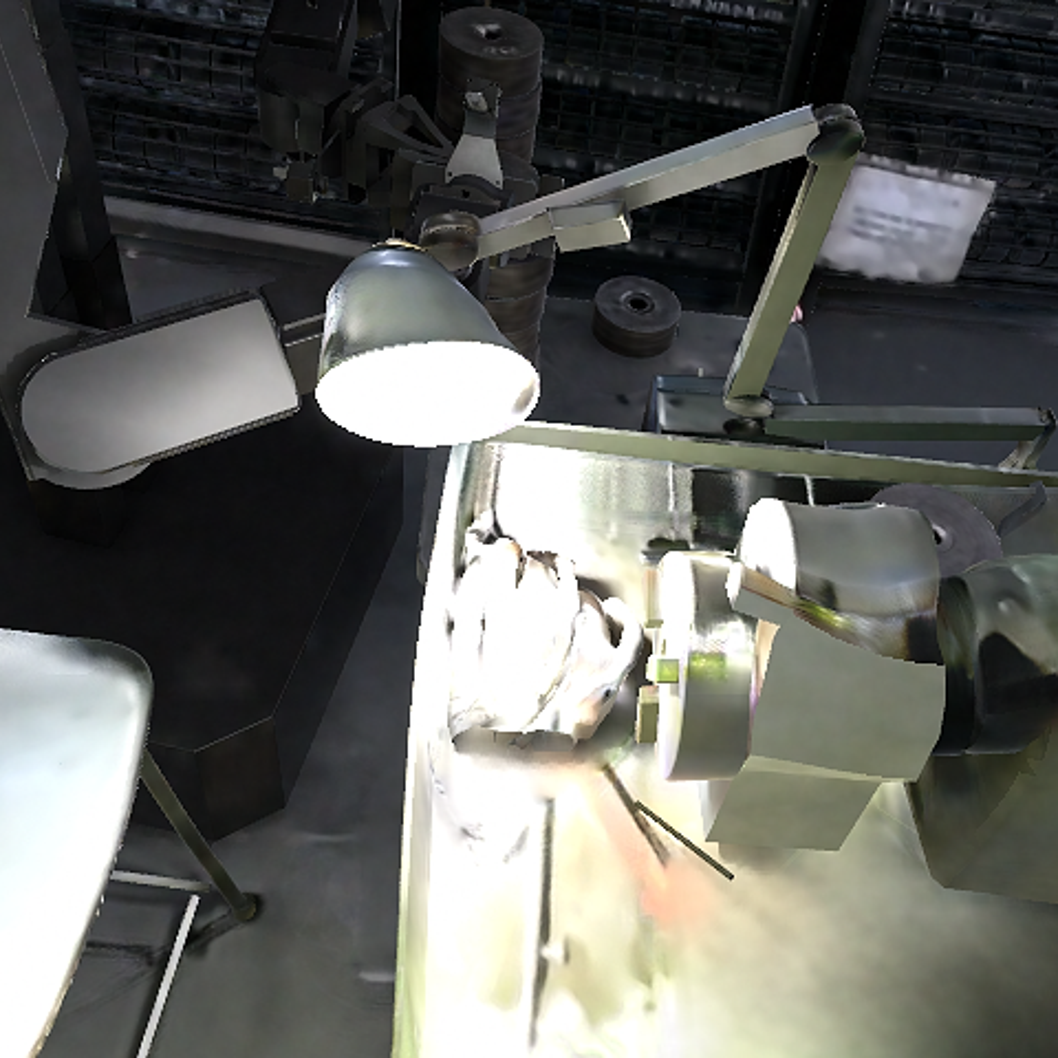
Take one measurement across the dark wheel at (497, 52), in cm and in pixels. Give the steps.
True size ~ 9.3 cm
Edges: (438, 47), (541, 57)
Apparent size = sqrt((541 - 438)**2 + (57 - 47)**2) = 103 px
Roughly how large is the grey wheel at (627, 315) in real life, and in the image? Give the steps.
True size ~ 9.7 cm
Edges: (593, 309), (678, 326)
Apparent size = sqrt((678 - 593)**2 + (326 - 309)**2) = 87 px
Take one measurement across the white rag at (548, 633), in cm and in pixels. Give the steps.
True size ~ 13.3 cm
Edges: (538, 751), (555, 553)
Apparent size = sqrt((555 - 538)**2 + (751 - 553)**2) = 199 px
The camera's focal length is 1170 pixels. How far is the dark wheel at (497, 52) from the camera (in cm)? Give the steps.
Distance = focal length * true size / apparent size = 1170 * 9.3 / 103 = 105.6 cm
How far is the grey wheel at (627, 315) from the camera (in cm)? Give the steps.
Distance = focal length * true size / apparent size = 1170 * 9.7 / 87 = 130.4 cm
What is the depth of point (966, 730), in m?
0.594
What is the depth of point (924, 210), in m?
2.167
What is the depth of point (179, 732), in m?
1.251
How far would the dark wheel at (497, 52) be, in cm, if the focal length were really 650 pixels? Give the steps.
Distance = focal length * true size / apparent size = 650 * 9.3 / 103 = 58.7 cm
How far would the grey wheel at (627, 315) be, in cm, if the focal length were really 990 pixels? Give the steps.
Distance = focal length * true size / apparent size = 990 * 9.7 / 87 = 110.4 cm
